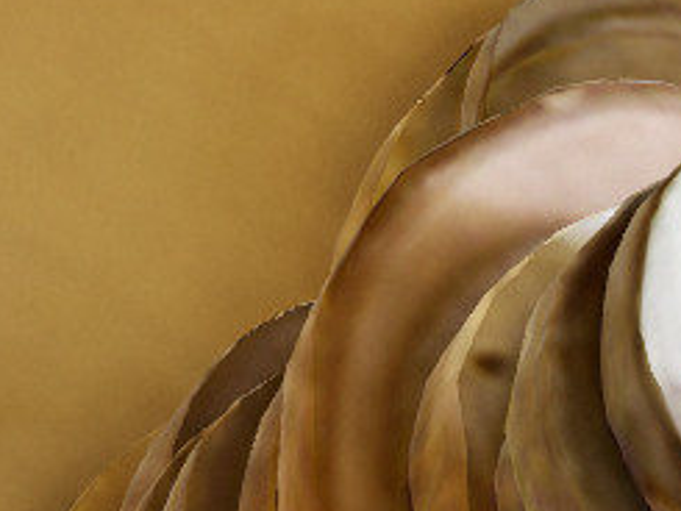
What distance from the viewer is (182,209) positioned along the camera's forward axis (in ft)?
1.962

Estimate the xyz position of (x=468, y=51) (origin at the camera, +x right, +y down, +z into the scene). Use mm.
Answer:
(12, -19, 601)

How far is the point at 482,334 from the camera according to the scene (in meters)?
0.503

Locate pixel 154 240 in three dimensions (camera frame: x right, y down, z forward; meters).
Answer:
(-0.017, -0.001, 0.596)

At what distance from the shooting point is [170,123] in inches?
23.69

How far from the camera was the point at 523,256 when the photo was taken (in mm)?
524

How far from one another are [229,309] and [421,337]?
79 millimetres

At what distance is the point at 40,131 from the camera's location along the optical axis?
1.959 ft

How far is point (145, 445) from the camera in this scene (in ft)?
1.898

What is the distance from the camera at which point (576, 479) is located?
1.563ft

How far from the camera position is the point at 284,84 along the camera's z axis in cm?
60.7

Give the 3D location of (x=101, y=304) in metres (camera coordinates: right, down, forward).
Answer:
(-0.022, 0.004, 0.591)

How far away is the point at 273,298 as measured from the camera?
23.49 inches

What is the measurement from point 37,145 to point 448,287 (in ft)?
0.281
